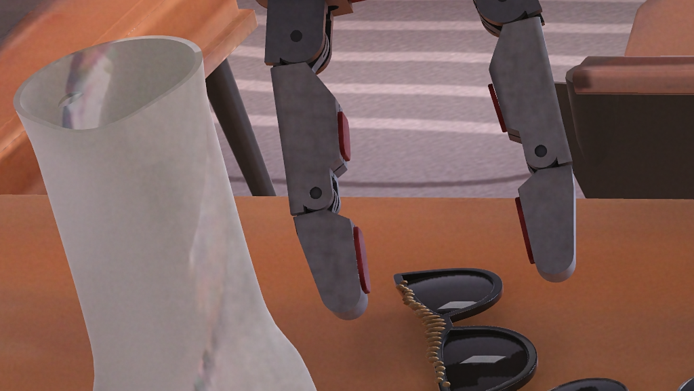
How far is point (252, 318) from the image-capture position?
47.39 inches

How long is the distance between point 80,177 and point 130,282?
0.054 m

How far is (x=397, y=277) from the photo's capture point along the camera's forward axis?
1.373m

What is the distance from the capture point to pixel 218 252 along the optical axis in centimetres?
118.1

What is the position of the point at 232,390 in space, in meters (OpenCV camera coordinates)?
(-0.050, 0.086, 1.196)

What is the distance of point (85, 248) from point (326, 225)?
0.524 ft

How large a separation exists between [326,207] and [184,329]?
0.465 ft

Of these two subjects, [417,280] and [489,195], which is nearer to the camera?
[417,280]

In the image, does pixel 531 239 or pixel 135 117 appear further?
pixel 531 239

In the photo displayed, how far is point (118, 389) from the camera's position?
1.204 meters

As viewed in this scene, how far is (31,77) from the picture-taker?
1191 mm

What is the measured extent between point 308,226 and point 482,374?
110mm

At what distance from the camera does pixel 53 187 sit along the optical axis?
3.835 feet

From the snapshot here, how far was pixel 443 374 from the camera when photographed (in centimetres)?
127.1

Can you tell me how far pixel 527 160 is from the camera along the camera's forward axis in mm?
1287

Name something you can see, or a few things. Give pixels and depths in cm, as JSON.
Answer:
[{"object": "white jug vase", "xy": [113, 184], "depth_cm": 114.8}, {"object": "black cat eye sunglasses", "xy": [516, 354], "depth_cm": 128.1}]

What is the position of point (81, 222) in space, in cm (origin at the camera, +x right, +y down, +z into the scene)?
(-11.4, 1.1, 116.6)

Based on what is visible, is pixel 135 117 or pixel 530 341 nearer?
pixel 135 117
